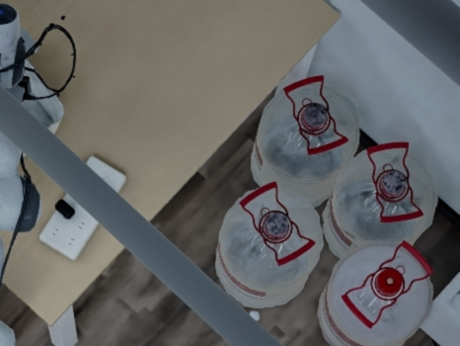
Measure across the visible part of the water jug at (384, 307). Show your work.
Actual size: about 26.2 cm
Edge pixels: (338, 262), (412, 335)
Size in the image = sqrt((412 - 338)^2 + (335 - 262)^2) = 104 px
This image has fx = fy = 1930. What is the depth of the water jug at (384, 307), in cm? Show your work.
Distance = focal length * actual size / size in the image = 1930 * 26.2 / 104 = 486.2 cm
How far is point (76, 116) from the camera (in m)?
4.580
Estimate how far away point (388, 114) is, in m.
5.010
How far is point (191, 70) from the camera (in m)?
4.608
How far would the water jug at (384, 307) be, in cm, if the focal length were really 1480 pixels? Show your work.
Distance = focal length * actual size / size in the image = 1480 * 26.2 / 104 = 372.8 cm
